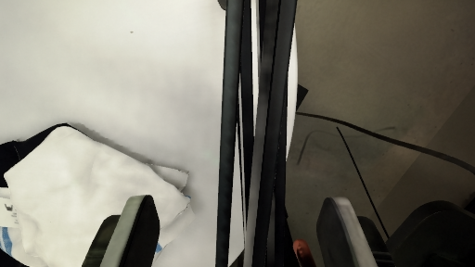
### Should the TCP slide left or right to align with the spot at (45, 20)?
Left.

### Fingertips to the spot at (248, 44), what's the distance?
~5.5cm.

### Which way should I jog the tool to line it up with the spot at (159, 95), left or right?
Left.

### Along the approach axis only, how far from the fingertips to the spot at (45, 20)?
~24.4cm.

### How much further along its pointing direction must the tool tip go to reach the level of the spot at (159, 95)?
~21.8cm.

